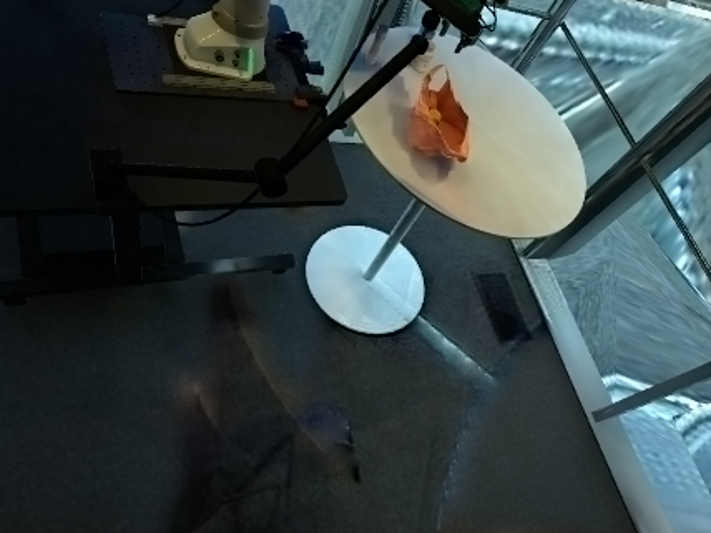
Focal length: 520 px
what depth is the salmon-pink plastic bag at pixel (447,140) at
Answer in meters. A rough figure will do.
1.6
Give me the range from the camera to the spot at (394,83). Answer in meters. A rough figure will do.
1.7
Between the spot at (359,198) and the spot at (188,472), what's closest to the camera?
spot at (188,472)
Guess how far the spot at (183,125) is from the lens. Answer in meters. A rough figure will do.
1.3
Estimate the distance between the camera and the spot at (343,430). Answer in meters. A rough figure will do.
2.1
Is the spot at (540,113) farther from the camera than the spot at (268,357)? (Y/N)
N
How far is the spot at (540,113) from the salmon-pink plastic bag at pixel (447,140) in meters? A rough figure will do.
0.5
